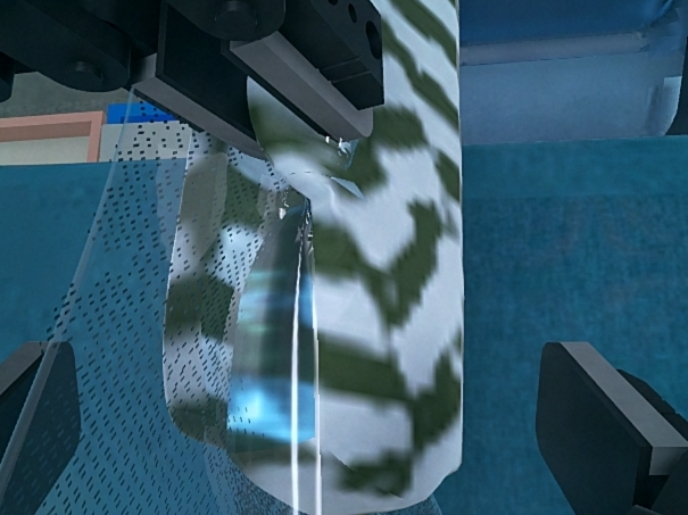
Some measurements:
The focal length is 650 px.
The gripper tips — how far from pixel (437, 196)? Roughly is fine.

0.05 metres

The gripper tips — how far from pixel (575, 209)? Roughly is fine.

0.30 metres

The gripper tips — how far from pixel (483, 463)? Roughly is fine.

0.25 metres

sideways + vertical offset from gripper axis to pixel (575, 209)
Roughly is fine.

0.15 metres right / 0.02 metres down

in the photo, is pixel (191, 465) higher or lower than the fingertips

lower

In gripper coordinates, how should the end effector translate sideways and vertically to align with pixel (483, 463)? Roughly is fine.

0.09 metres right / 0.14 metres down

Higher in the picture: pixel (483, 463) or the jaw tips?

the jaw tips

